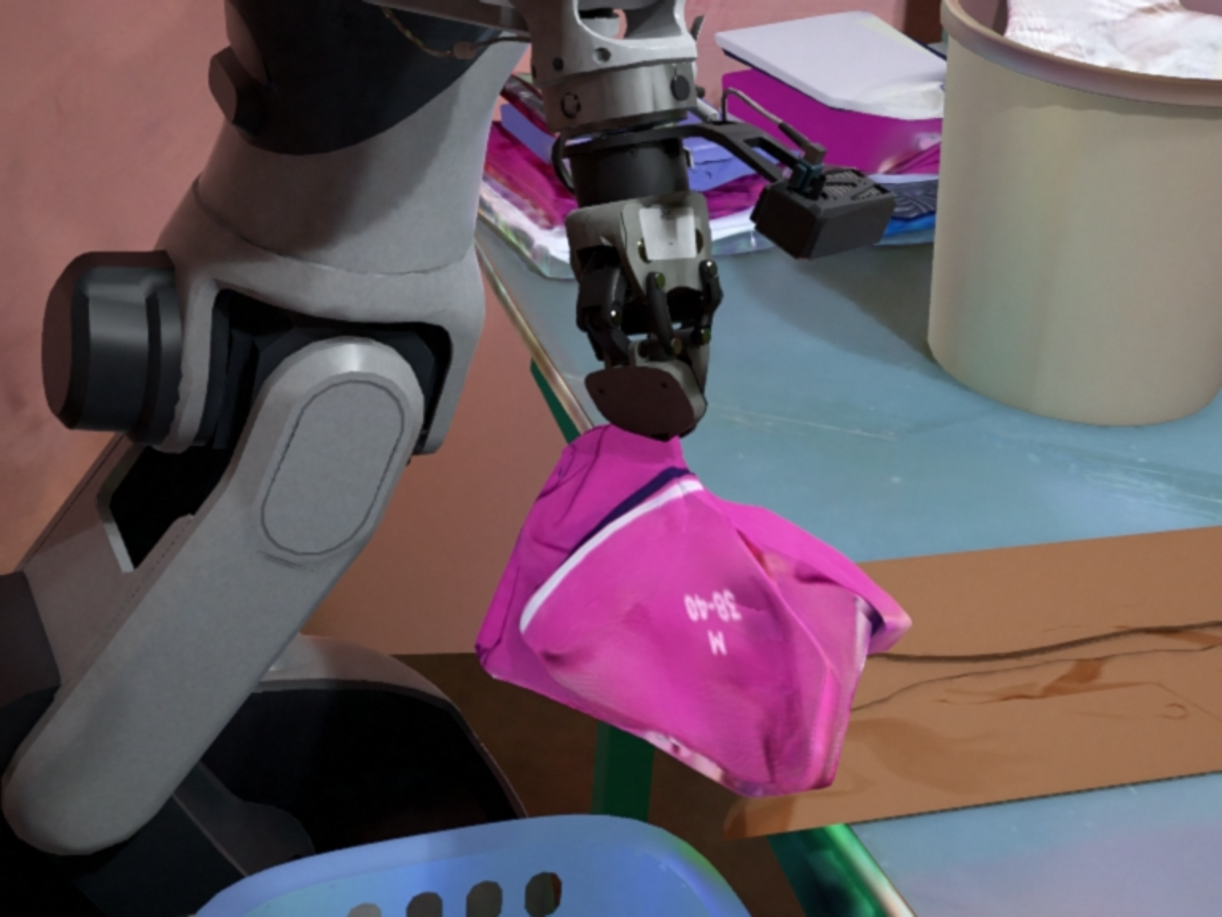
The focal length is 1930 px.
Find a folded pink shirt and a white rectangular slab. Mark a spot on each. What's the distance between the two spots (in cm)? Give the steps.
Folded pink shirt: pixel (607, 600), depth: about 95.6 cm
White rectangular slab: pixel (864, 56), depth: about 181.0 cm
Difference across the image: about 50.7 cm
Depth difference = 181.0 - 95.6 = 85.4 cm
Straight-line distance = sqrt(difference across the image^2 + depth difference^2) = sqrt(50.7^2 + 85.4^2) = 99.3 cm
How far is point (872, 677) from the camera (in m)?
1.191
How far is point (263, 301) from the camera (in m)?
1.519
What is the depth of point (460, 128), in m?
1.430
